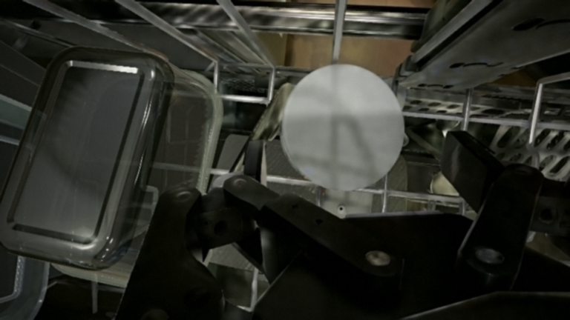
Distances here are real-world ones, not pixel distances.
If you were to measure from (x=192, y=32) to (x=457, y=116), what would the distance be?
24.0 cm

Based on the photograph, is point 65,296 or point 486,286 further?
point 65,296

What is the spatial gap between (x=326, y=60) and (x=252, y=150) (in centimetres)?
70.6

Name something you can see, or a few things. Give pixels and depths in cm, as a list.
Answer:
- small white ramekin (344,107): 18.9 cm
- dishwasher rack (446,30): 12.0 cm

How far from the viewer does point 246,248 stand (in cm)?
11.9

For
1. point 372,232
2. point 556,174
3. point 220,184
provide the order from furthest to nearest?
point 556,174, point 220,184, point 372,232

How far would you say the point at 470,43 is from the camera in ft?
0.39

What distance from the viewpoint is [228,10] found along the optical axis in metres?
0.12

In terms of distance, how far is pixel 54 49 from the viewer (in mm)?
542

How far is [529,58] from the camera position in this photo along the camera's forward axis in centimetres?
13.9

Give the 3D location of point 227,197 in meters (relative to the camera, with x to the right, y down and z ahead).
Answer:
(-0.020, 0.013, 0.114)

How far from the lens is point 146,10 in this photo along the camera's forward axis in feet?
0.45

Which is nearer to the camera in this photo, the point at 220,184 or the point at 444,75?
the point at 220,184

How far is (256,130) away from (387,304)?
0.459 ft

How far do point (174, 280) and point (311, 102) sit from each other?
0.426ft

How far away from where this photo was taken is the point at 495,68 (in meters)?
0.16

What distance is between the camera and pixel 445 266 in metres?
0.08

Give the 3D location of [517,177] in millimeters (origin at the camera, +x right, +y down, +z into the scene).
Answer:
(79, 6, 112)
